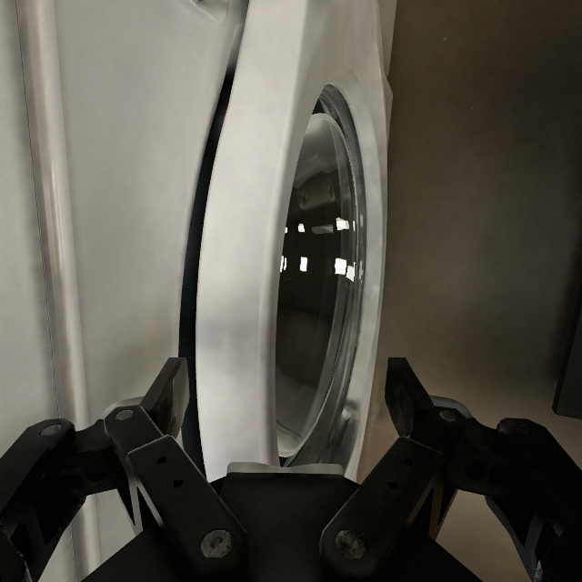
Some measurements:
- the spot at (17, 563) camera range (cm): 7.4
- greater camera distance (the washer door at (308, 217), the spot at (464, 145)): spot at (464, 145)
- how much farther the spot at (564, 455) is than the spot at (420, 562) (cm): 2.3
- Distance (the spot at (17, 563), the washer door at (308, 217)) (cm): 50.1
